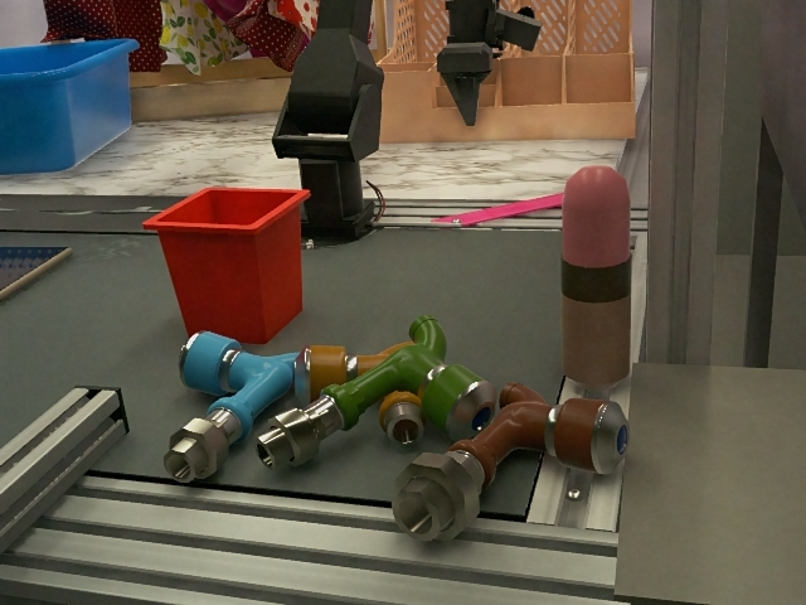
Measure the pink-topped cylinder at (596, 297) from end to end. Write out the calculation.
Actual size ≈ 13.7 cm
Edges: (596, 165), (596, 390)
Size in pixels = 390 − 165 = 225 px
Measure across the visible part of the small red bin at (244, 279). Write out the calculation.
Actual size ≈ 10.1 cm
Edges: (166, 263), (302, 267)
Size in pixels = √((302 − 166)² + (267 − 263)²) = 136 px
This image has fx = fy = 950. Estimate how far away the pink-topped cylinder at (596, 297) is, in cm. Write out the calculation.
Depth = focal length × actual size / size in pixels = 950 × 13.7 / 225 = 57.8 cm
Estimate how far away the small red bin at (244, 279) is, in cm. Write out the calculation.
Depth = focal length × actual size / size in pixels = 950 × 10.1 / 136 = 70.6 cm
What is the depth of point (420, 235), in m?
0.879
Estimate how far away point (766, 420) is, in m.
0.538
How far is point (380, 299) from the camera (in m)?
0.744
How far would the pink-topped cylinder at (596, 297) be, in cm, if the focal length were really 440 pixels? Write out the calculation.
Depth = focal length × actual size / size in pixels = 440 × 13.7 / 225 = 26.8 cm
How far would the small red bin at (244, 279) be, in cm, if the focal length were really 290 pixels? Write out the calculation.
Depth = focal length × actual size / size in pixels = 290 × 10.1 / 136 = 21.5 cm
